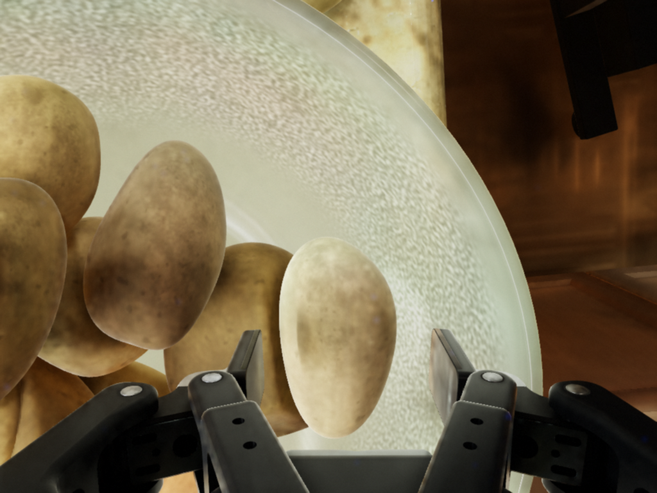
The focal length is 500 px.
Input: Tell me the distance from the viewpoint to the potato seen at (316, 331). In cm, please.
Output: 18.2 cm
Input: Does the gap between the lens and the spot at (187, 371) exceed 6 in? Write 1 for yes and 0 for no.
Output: 1
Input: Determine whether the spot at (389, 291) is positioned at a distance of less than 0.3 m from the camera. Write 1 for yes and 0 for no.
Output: 1
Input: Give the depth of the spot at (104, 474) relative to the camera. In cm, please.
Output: 12.1 cm
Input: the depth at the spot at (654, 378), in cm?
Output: 60.6 cm
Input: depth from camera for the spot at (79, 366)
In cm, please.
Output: 19.2 cm
